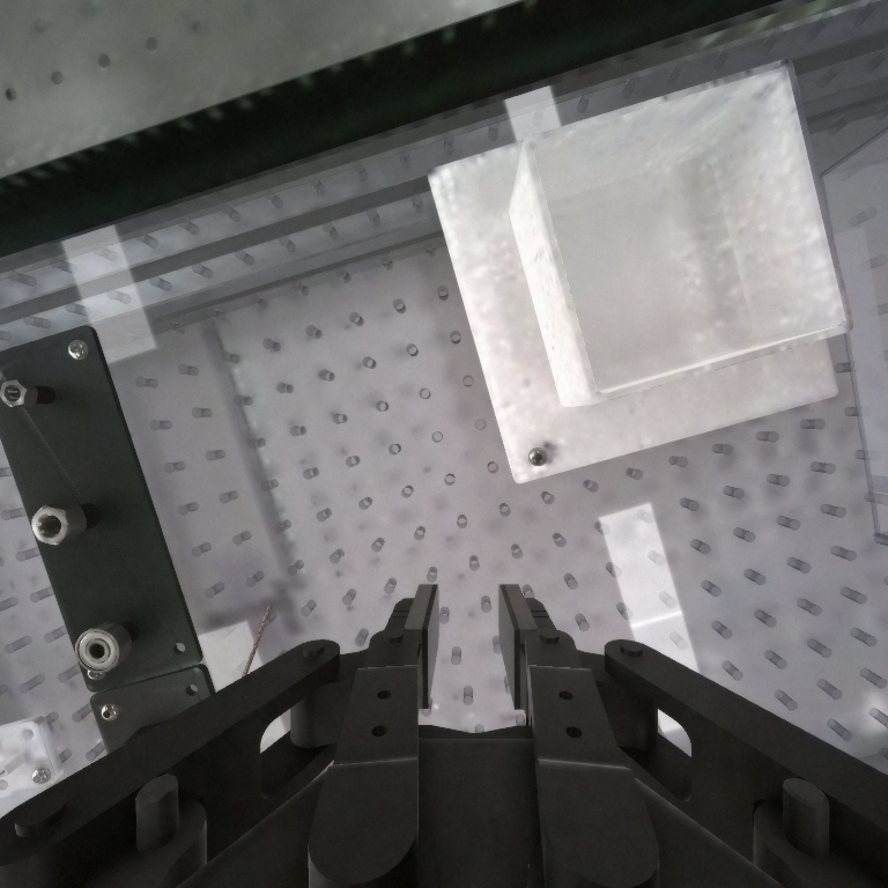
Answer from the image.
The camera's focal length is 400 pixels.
Straight-line distance, gripper fingertips to the medium metal ring @ 56,537?
1) 219 millimetres 2) 146 millimetres
Answer:
1)
how should u move the fingers to reach the small white block @ 17,756 (side, height, depth)
1) left by 257 millimetres, up by 121 millimetres and forward by 85 millimetres 2) right by 257 millimetres, down by 121 millimetres and forward by 85 millimetres 3) right by 257 millimetres, up by 121 millimetres and forward by 85 millimetres 4) left by 257 millimetres, down by 121 millimetres and forward by 85 millimetres
Answer:
4)
Sideways adjustment for the white square box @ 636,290?
1) right by 88 millimetres 2) left by 88 millimetres
Answer:
1)
Need the left-right offset of the spot at 154,133 wrt the fingertips.
1) left by 156 millimetres 2) right by 156 millimetres
Answer:
1)
How far is the large metal ring @ 90,645 from the end of the gripper fingers?
1) 132 millimetres 2) 213 millimetres
Answer:
2)
Horizontal alignment with the spot at 735,123 requires moving which way, left or right?
1) left 2) right
Answer:
2)
